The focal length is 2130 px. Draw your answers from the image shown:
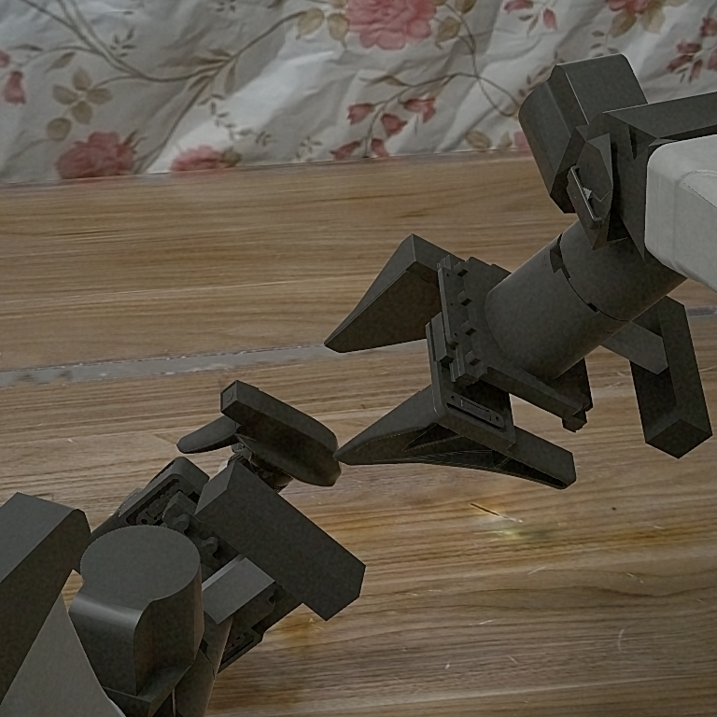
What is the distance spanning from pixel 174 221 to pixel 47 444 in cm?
29.6

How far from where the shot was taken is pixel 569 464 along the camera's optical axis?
1.111 metres

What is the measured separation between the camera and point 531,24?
1.744 metres

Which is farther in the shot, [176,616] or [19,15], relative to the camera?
[19,15]

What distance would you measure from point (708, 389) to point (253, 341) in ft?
1.095

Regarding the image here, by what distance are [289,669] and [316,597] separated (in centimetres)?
23.2

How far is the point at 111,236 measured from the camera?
5.541 feet

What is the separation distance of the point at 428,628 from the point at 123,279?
448 millimetres

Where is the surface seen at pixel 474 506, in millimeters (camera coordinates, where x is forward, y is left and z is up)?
(1423, -78, -99)

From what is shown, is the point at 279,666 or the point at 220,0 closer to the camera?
the point at 279,666

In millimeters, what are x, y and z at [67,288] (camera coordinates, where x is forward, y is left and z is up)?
(1629, 222, 53)

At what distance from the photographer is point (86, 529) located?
0.838m

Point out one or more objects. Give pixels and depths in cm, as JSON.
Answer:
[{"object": "black sprayer", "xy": [261, 442], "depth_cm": 114.3}]

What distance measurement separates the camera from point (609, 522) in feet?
4.625

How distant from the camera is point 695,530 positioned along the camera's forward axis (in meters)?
1.403

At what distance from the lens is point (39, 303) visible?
161.3cm

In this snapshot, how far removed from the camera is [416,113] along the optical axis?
1777 millimetres

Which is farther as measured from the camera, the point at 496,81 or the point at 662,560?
the point at 496,81
